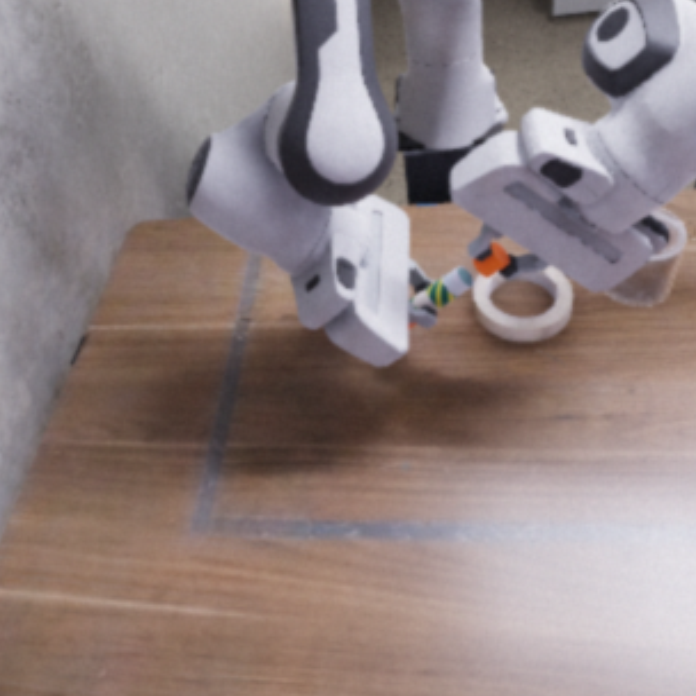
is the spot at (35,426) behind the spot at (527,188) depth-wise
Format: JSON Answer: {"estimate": true}
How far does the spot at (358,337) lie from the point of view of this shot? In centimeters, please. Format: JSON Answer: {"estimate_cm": 65.6}
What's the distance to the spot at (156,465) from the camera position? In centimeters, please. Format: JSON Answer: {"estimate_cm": 79.7}
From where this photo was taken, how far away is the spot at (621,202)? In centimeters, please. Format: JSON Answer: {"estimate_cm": 56.8}
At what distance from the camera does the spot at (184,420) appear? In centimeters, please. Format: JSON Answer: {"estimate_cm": 82.9}
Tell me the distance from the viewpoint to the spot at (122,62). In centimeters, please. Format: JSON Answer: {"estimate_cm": 103.4}
